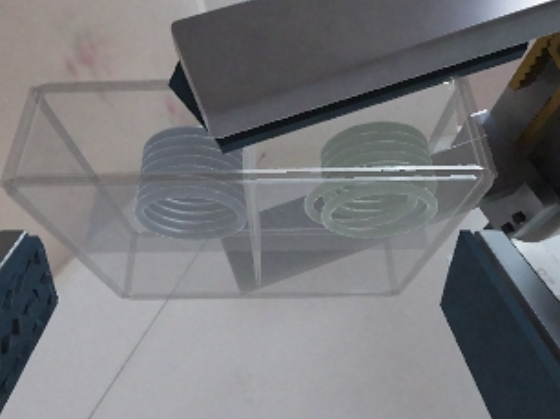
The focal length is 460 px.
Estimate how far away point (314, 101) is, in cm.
6.4
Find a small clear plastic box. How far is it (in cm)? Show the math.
Position in the image: (407, 155)
Edges: (5, 191), (492, 185)
Apparent size = √((492 - 5)² + (191 - 185)²) = 487 px
Actual size ≈ 7.1 cm
Depth = focal length · actual size / apparent size = 460 · 7.1 / 487 = 6.7 cm
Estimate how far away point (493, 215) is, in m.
0.157
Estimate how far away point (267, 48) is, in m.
0.064
